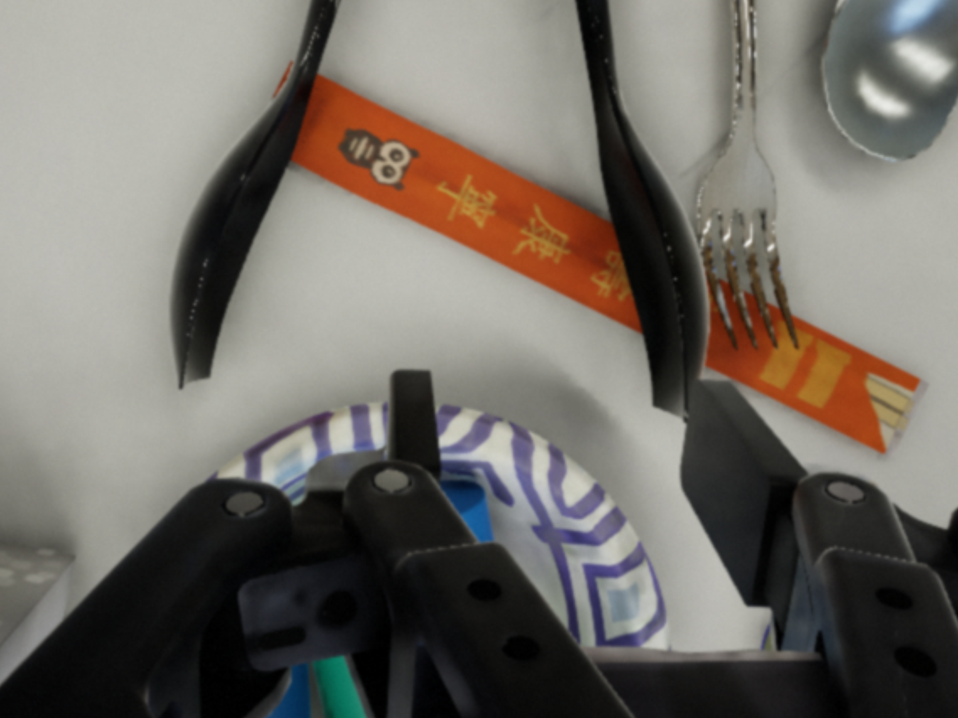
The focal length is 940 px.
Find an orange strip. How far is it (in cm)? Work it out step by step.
Location: (419, 184)
Opposite edges: (460, 242), (498, 165)
Size in the image = √((498 - 460)² + (242 - 165)²) = 86 px
Physical size ≈ 2.6 cm
Depth = focal length · physical size / size in the image = 940 · 2.6 / 86 = 28.4 cm
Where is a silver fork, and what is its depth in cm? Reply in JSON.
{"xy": [721, 192], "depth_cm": 29.2}
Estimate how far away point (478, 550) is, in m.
0.10
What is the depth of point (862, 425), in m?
0.30
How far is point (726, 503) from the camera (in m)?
0.15
